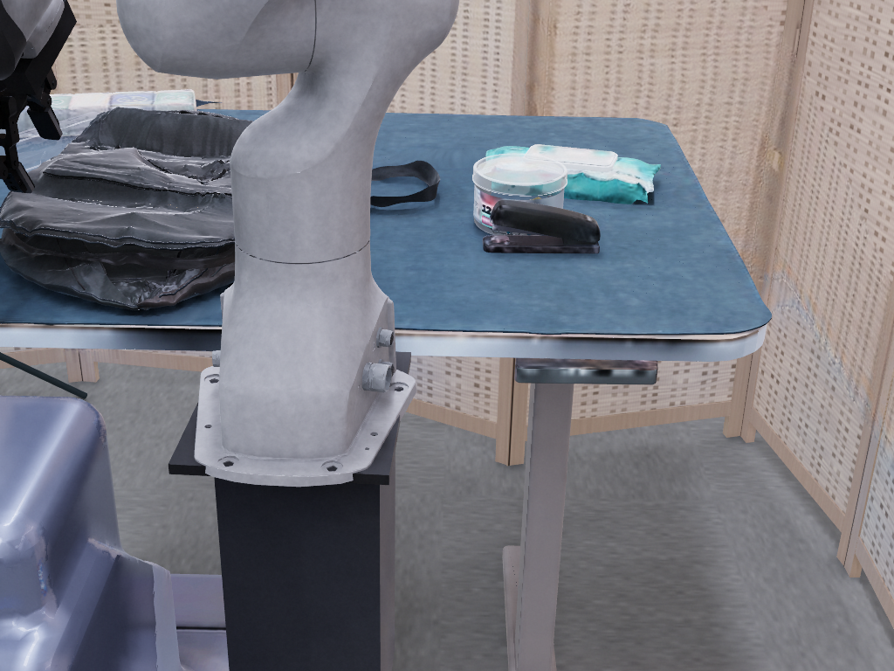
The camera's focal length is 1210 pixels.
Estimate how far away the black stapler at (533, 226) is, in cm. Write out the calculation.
True size ≈ 11.6 cm
Endpoints: (492, 226), (598, 226)
Size in pixels = 598 − 492 = 106 px
Distance = focal length × true size / size in pixels = 1210 × 11.6 / 106 = 132.4 cm
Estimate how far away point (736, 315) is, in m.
1.201
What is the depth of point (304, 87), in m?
0.942
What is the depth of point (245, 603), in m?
1.077
